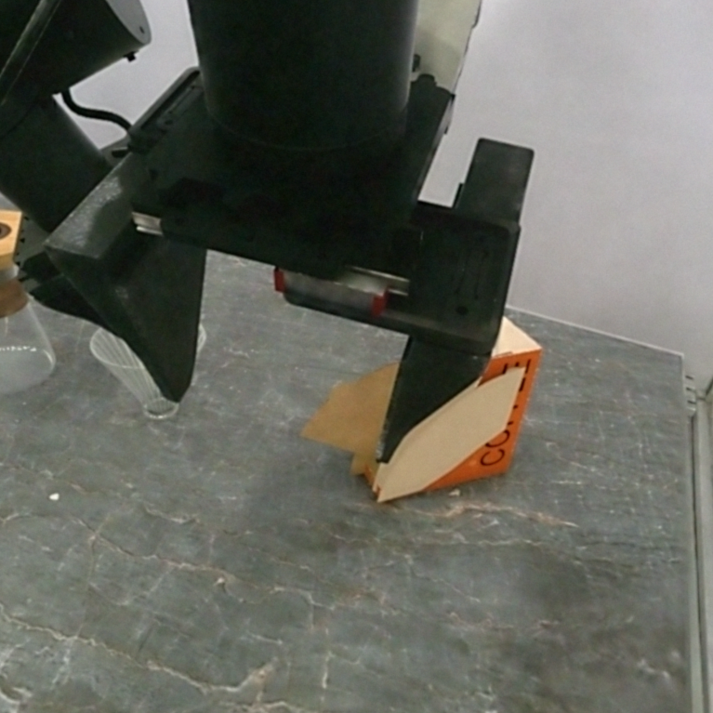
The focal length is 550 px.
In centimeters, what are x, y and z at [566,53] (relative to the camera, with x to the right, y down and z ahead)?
(23.4, -33.5, 64.2)

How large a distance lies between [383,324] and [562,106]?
63.2 centimetres

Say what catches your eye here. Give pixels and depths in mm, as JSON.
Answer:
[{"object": "orange coffee filter holder", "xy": [522, 347], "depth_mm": 451}]

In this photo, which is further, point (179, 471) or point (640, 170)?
point (640, 170)

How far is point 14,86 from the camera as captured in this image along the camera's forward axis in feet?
0.891

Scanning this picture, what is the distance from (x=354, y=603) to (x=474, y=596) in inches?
3.40

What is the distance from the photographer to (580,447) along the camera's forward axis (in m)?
0.534

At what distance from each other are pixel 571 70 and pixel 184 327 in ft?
2.012

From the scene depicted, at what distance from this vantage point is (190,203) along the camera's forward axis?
15.3 centimetres

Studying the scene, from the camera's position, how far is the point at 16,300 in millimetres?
507

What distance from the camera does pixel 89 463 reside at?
46.0 cm

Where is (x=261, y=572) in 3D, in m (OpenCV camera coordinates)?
(-0.068, 0.155, 0.384)

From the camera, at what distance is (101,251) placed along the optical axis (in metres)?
0.167

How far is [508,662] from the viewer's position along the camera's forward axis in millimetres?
343

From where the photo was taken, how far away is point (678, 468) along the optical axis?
52.0 cm

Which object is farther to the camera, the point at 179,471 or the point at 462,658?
the point at 179,471

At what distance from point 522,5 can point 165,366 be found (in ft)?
2.091

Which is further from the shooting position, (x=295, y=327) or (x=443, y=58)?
(x=295, y=327)
